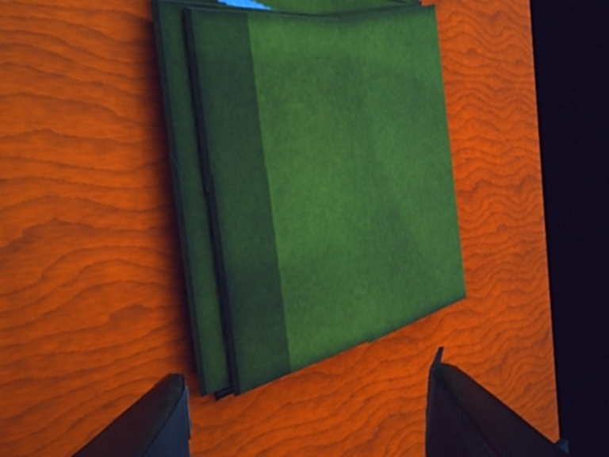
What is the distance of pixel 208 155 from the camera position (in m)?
0.188

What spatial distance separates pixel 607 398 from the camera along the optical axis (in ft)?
4.931

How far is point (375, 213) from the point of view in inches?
9.62

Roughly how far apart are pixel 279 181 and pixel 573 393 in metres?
1.598

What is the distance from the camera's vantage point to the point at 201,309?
0.189m

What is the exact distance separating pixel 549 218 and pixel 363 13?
1.442 metres

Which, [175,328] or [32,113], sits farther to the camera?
[175,328]

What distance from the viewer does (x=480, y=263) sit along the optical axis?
0.344 metres

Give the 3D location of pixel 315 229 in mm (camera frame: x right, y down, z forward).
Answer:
(4, 0, 220)

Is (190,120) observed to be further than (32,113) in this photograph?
Yes

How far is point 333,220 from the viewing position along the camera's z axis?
22.7cm

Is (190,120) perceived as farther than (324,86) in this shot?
No

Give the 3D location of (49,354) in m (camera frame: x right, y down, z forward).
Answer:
(-0.073, 0.036, 0.167)

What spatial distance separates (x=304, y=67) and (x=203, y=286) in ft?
0.298

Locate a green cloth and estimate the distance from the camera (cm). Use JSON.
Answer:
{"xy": [335, 102], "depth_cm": 23.0}

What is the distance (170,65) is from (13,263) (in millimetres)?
75

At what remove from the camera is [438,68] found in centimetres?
28.8

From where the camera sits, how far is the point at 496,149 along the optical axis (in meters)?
0.363
